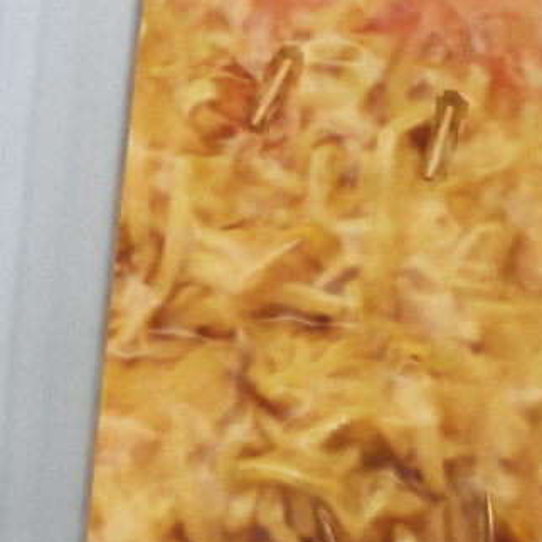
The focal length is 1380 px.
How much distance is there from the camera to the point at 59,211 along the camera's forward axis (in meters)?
0.183

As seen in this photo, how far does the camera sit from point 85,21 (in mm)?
180

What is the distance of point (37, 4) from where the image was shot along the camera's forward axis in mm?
179

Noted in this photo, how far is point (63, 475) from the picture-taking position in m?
0.190

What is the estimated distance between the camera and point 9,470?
0.624 ft

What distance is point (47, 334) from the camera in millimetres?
186

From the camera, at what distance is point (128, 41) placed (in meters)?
0.180
